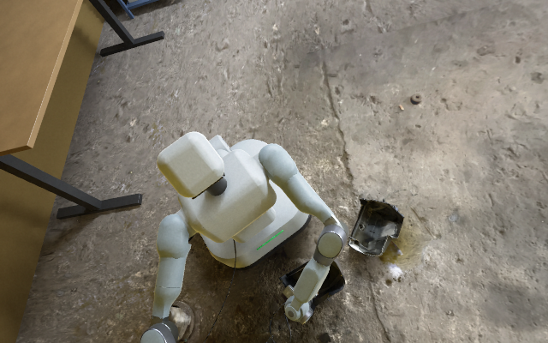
I'd like the distance from the camera to the dark grey open casing near (384, 211). In metres, please.
=> 1.66 m
is the spot at (41, 297) behind the spot at (270, 160) depth-wise
=> Yes
Depth of the spot at (19, 216) from the viewer? In metres, please.
=> 2.09 m
distance camera the spot at (338, 213)
In metres, please.
=> 1.77 m
What distance separates the spot at (71, 342) from the camera? In metres, please.
=> 1.84 m
Straight-line distance, the spot at (71, 342) to the dark grey open casing near (384, 211)? In metres, please.
=> 1.89 m
Estimate the camera's range to the spot at (394, 67). In metres, please.
=> 2.11 m
